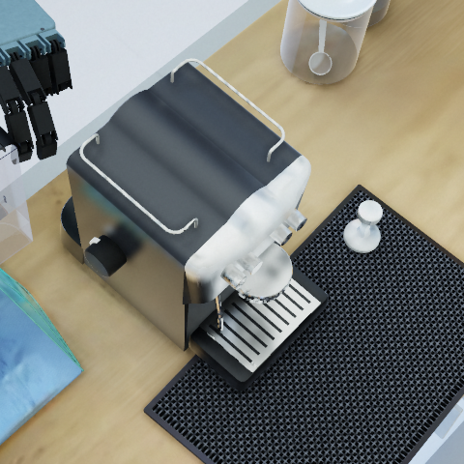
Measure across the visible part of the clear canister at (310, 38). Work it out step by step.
Physical span ~ 11.3 cm
Endpoints: (283, 34), (360, 48)
Apparent span = sqrt((360 - 283)**2 + (48 - 34)**2) = 78 px
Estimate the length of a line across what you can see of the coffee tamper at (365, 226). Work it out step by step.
Physical span ~ 4.4 cm
Endpoints: (354, 219), (380, 236)
Apparent span = sqrt((380 - 354)**2 + (236 - 219)**2) = 31 px
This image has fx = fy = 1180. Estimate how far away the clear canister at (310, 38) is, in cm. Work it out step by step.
Distance from the camera = focal length * physical span / apparent span = 1180 * 11.3 / 78 = 170.9 cm
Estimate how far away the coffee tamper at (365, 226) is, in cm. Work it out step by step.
Distance from the camera = focal length * physical span / apparent span = 1180 * 4.4 / 31 = 167.5 cm
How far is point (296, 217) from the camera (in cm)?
136.1
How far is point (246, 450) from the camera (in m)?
1.464
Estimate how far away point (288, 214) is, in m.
1.316
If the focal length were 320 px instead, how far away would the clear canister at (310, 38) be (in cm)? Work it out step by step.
Distance from the camera = focal length * physical span / apparent span = 320 * 11.3 / 78 = 46.4 cm
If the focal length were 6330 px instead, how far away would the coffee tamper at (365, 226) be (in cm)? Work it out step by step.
Distance from the camera = focal length * physical span / apparent span = 6330 * 4.4 / 31 = 898.5 cm
